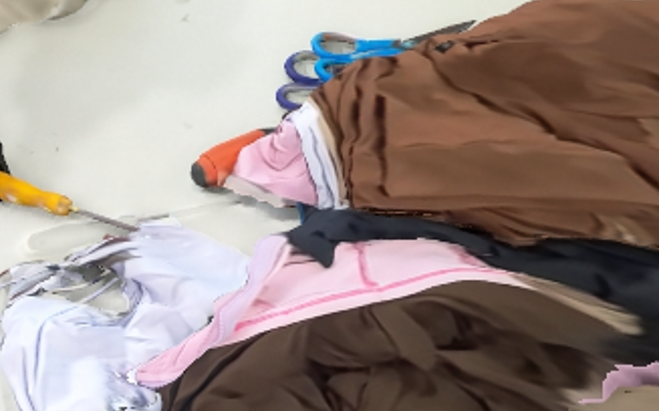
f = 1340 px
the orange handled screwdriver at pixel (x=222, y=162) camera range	44.9 in.
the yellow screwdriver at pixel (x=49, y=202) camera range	44.2 in.
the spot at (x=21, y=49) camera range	48.9 in.
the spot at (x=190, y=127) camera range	47.3 in.
